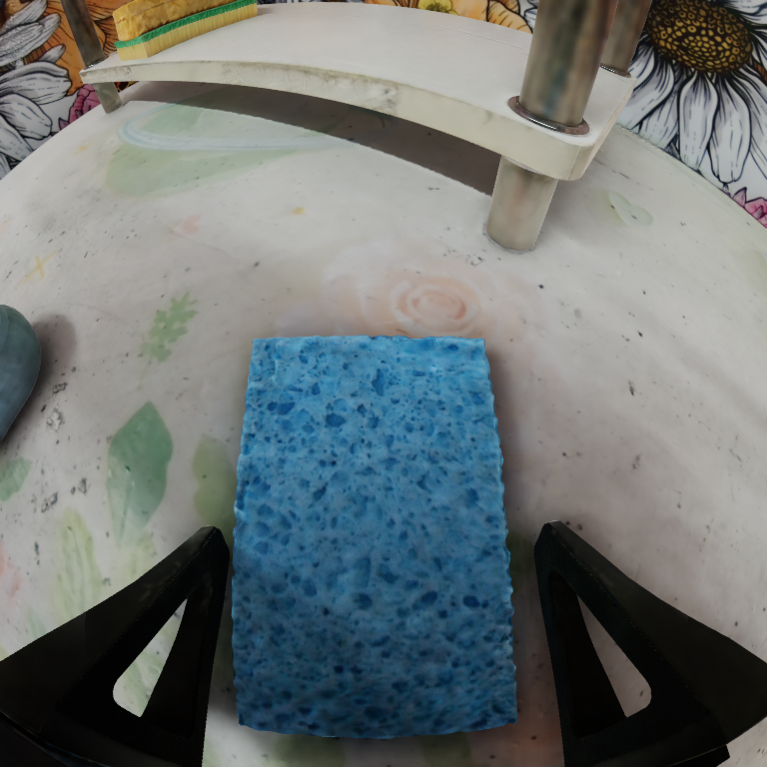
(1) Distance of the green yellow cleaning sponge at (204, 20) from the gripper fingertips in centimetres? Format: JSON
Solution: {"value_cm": 38.3}
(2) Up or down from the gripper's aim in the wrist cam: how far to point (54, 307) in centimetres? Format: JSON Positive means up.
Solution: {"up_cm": 5.2}
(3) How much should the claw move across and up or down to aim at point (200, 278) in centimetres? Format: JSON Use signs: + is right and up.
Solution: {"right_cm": -8.3, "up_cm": 5.5}
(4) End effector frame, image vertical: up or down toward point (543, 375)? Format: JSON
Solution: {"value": "up"}
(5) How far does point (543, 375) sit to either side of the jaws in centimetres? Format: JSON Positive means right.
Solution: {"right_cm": 6.0}
